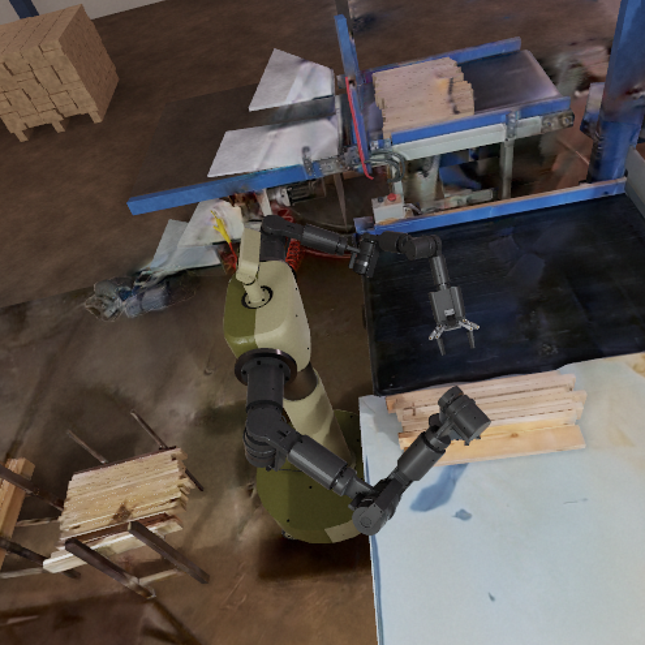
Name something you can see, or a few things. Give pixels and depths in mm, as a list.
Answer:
- grey control box [383,214]: 2140 mm
- dark metal rack [22,481]: 2251 mm
- planks [399,98]: 2907 mm
- wooden plank [493,394]: 1450 mm

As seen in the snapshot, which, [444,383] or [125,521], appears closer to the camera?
[444,383]

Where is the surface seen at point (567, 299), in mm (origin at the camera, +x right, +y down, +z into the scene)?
(865, -82, 1728)

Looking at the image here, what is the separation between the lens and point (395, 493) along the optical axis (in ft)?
3.462

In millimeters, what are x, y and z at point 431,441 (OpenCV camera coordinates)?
(229, 247, 1021)

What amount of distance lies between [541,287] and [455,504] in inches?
35.22

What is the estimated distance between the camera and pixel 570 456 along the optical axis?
133.4 cm

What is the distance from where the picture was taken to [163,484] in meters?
2.073

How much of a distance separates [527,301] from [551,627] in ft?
3.459

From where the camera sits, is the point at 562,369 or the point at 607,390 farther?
the point at 562,369

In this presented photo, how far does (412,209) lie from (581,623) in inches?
63.98

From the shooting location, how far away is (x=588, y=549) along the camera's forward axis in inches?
45.97

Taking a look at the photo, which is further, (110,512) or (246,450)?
(110,512)

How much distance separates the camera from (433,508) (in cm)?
133.0

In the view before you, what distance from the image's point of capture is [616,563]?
3.712 feet

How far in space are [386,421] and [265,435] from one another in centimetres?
52.3

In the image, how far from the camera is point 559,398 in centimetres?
139.0

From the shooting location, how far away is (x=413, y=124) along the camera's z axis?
8.825 ft
